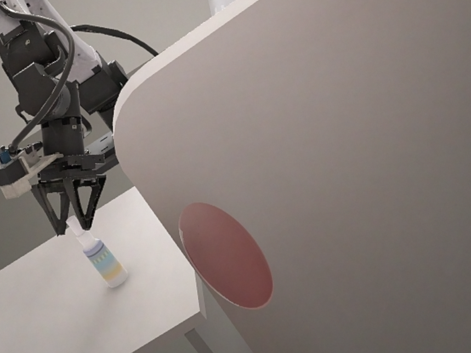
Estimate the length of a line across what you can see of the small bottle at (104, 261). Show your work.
Actual size ≈ 7.8 cm
Endpoints: (88, 240), (121, 283)
Size in the image = √((121 − 88)² + (283 − 240)²) = 54 px
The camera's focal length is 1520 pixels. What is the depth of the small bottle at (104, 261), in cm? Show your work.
Distance from the camera = focal length × actual size / size in the image = 1520 × 7.8 / 54 = 219.6 cm
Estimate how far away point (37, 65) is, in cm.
205.1
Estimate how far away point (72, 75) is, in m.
2.436
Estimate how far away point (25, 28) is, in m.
2.132
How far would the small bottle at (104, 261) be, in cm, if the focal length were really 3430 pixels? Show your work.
Distance from the camera = focal length × actual size / size in the image = 3430 × 7.8 / 54 = 495.4 cm
